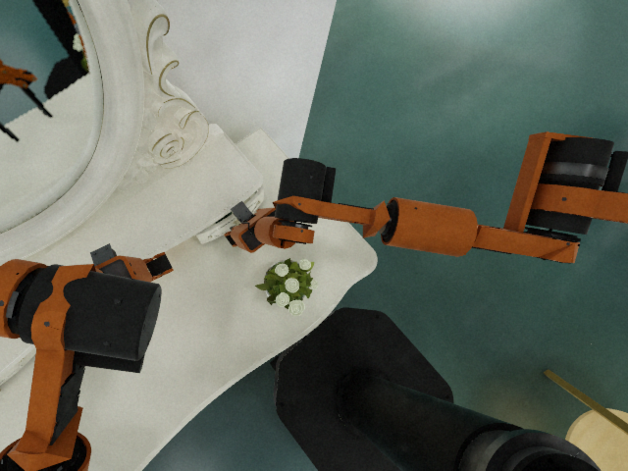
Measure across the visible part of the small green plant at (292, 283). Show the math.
True size ≈ 10.3 cm
Edge pixels: (267, 269), (310, 294)
Size in the image = √((310 − 267)² + (294 − 269)²) = 50 px
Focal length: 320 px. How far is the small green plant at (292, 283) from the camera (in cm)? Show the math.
Distance = focal length × true size / size in the image = 320 × 10.3 / 50 = 65.9 cm
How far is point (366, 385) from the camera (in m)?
0.863
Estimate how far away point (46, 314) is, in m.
0.193
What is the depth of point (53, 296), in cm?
19.8
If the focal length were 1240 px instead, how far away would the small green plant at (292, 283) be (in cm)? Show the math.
Distance = focal length × true size / size in the image = 1240 × 10.3 / 50 = 255.4 cm
